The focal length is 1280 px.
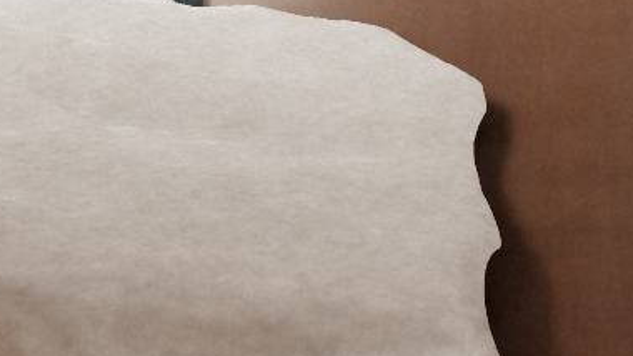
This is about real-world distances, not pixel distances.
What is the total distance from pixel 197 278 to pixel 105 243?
0.039 ft

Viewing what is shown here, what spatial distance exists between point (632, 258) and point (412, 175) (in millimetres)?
29

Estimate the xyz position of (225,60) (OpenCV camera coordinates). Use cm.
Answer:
(-1.5, -1.9, 21.0)

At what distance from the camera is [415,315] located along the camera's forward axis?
125 mm

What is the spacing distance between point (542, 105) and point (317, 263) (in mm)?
83

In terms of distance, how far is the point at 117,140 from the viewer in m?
0.170

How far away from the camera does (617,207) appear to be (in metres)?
0.170

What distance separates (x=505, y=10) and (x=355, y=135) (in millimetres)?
82

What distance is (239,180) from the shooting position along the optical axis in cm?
15.6

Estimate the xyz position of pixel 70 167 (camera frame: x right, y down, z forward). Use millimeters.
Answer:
(-30, -1, 158)

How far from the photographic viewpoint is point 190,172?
157 mm

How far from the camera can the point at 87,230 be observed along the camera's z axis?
13.7 cm

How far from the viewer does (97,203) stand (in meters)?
0.146

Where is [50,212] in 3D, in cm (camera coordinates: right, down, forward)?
(-2.9, 0.4, 14.2)

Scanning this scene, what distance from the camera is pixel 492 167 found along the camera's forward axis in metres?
0.184

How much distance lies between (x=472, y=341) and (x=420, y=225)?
2.7 centimetres

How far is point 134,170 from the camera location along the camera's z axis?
157 millimetres
